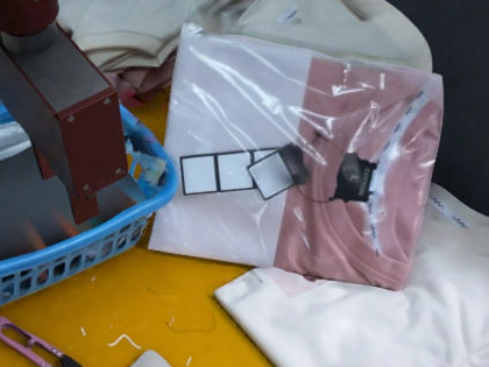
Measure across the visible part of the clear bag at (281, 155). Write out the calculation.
True size ≈ 27.9 cm
Edges: (165, 135), (430, 182)
Apparent size = √((430 - 165)² + (182 - 135)²) = 269 px
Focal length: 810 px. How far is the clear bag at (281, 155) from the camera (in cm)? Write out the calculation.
Distance = focal length × true size / apparent size = 810 × 27.9 / 269 = 84.0 cm
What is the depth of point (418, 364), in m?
0.792
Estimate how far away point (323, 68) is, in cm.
81.5
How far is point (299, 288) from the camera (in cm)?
85.2
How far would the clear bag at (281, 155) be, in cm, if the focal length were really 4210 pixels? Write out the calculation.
Distance = focal length × true size / apparent size = 4210 × 27.9 / 269 = 436.7 cm
